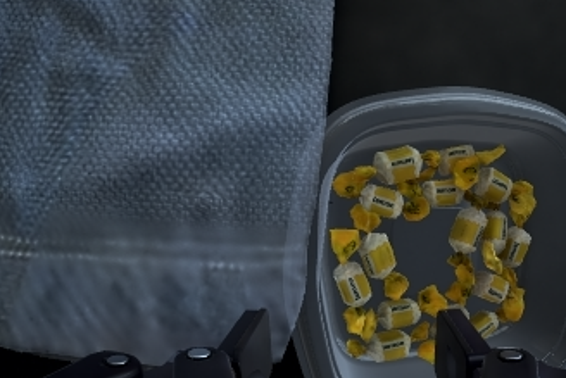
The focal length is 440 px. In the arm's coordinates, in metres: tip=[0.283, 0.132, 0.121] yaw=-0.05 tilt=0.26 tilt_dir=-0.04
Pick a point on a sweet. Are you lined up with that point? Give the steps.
Sweet: pixel (354, 283)
Spot straight below the gripper: (318, 290)
Error right in the image ≈ 0.026 m
Error up in the image ≈ -0.009 m
Image right, in the arm's axes = (cos(yaw), sin(yaw)) = (cos(-0.05), sin(-0.05)) = (0.999, -0.050)
Image up, in the arm's axes = (-sin(yaw), cos(yaw)) = (0.050, 0.999)
Move = error right × image right + error up × image up = 0.026 × (0.999, -0.050) + (-0.009) × (0.050, 0.999) = (0.026, -0.010) m
New position = tip + move = (0.283, 0.132) + (0.026, -0.010) = (0.309, 0.122) m
Distance to move = √(0.026² + (-0.010)²) = 0.028 m
Lined up (within 0.02 m)? 0.028 ≥ 0.02, so no
